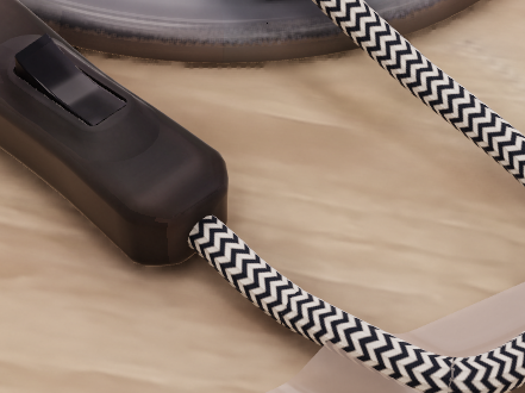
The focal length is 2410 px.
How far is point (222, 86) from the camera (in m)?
0.425
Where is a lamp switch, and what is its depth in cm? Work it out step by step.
Position in the image: (54, 112)
Endpoints: (37, 176), (115, 79)
Apparent size = √((115 - 37)² + (176 - 79)²) = 124 px
Actual size ≈ 2.2 cm
Depth = focal length · actual size / apparent size = 2410 · 2.2 / 124 = 42.8 cm
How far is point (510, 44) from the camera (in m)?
0.438
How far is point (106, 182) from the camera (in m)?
0.381
